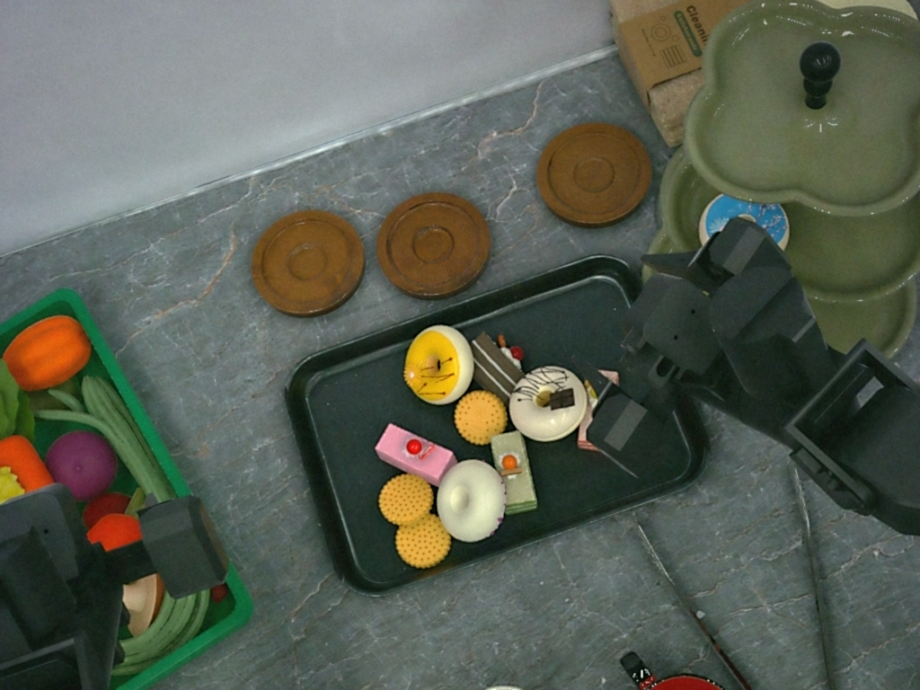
How wide is the brown coaster at pixel [314, 265], so I know how far to open the claw? In meters, please.
0.11 m.

How far is the brown coaster at pixel [314, 265] to the yellow pastry at pixel [446, 345]? In meters, please.
0.18 m.

The orange pumpkin at pixel [58, 349] is how far from the camera? In meters, please.
1.22 m.

The white donut at pixel [552, 388] width? In meters, please.
0.07 m.

